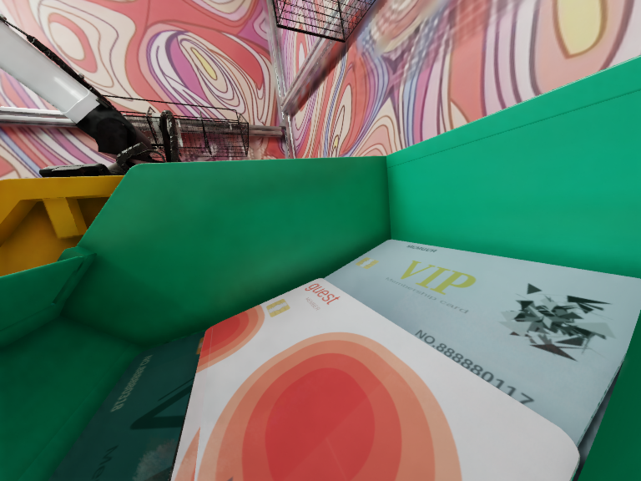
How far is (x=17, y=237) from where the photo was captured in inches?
3.23

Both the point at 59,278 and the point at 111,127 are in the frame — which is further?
the point at 111,127

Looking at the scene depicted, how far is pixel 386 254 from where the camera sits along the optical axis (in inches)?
4.10

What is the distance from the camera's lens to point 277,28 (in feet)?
2.384

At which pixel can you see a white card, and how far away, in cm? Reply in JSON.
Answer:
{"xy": [184, 468], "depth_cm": 3.7}

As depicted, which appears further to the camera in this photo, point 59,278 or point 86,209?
point 86,209

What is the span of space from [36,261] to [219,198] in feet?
0.280

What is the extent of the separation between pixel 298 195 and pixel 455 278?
0.258 ft

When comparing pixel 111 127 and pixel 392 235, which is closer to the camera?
pixel 392 235

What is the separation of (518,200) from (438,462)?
3.22 inches

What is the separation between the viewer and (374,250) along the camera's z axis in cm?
11.3

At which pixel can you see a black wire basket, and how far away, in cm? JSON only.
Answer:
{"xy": [302, 31], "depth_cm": 35.7}

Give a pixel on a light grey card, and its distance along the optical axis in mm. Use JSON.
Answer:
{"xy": [554, 313], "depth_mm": 46}

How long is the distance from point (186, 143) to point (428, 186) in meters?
0.787

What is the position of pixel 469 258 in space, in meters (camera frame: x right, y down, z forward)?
(0.059, 0.007, 0.076)

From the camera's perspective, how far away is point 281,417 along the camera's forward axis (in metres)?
0.040

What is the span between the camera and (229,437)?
0.128ft

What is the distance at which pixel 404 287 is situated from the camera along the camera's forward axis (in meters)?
0.074

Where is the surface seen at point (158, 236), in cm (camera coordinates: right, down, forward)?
(-6.9, -0.2, 8.1)

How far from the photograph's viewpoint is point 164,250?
0.082m
